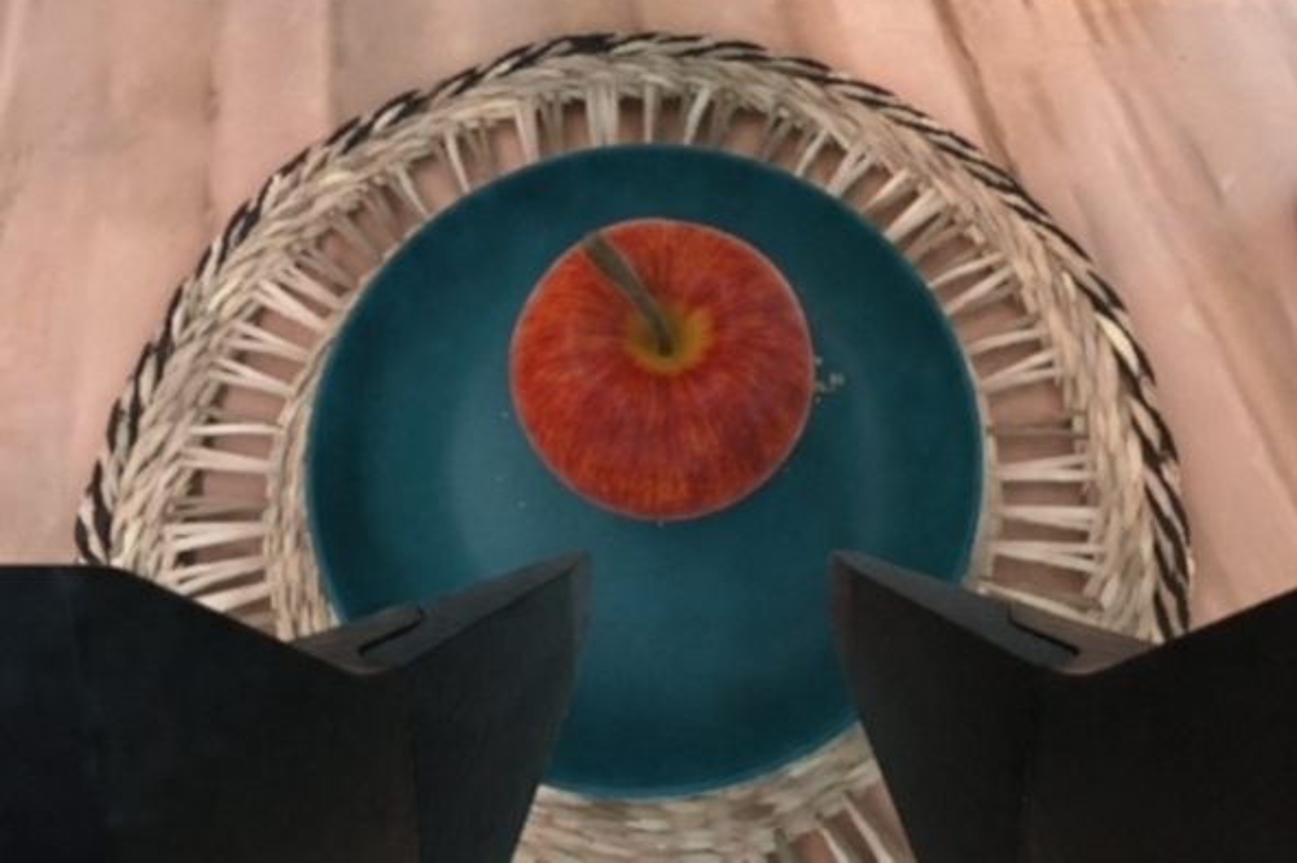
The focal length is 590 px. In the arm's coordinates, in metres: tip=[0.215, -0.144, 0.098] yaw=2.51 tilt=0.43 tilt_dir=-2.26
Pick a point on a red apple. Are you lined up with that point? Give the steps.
Red apple: pixel (651, 351)
Spot straight below the gripper: (697, 592)
Gap right in the image ≈ -0.011 m
Gap up in the image ≈ 0.053 m
Image right, in the arm's axes = (cos(yaw), sin(yaw)) = (cos(2.51), sin(2.51)) = (-0.807, 0.590)
Image up, in the arm's axes = (-sin(yaw), cos(yaw)) = (-0.590, -0.807)
Move = gap right · image right + gap up · image up = -0.011 · (-0.807, 0.590) + 0.053 · (-0.590, -0.807) = (-0.022, -0.049) m
Goal = tip + move = (0.215, -0.144) + (-0.022, -0.049) = (0.193, -0.193) m
Distance to move = √((-0.022)² + (-0.049)²) = 0.054 m
Lined up (within 0.02 m)? 0.054 ≥ 0.02, so no
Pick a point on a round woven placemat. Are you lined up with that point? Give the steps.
Round woven placemat: pixel (1116, 480)
Spot straight below the gripper: (697, 592)
Gap right in the image ≈ 0.148 m
Gap up in the image ≈ 0.038 m
Image right, in the arm's axes = (cos(yaw), sin(yaw)) = (cos(2.51), sin(2.51)) = (-0.807, 0.590)
Image up, in the arm's axes = (-sin(yaw), cos(yaw)) = (-0.590, -0.807)
Move = gap right · image right + gap up · image up = 0.148 · (-0.807, 0.590) + 0.038 · (-0.590, -0.807) = (-0.142, 0.057) m
Goal = tip + move = (0.215, -0.144) + (-0.142, 0.057) = (0.073, -0.087) m
Distance to move = √((-0.142)² + 0.057²) = 0.153 m
Lined up (within 0.02 m)? 0.153 ≥ 0.02, so no
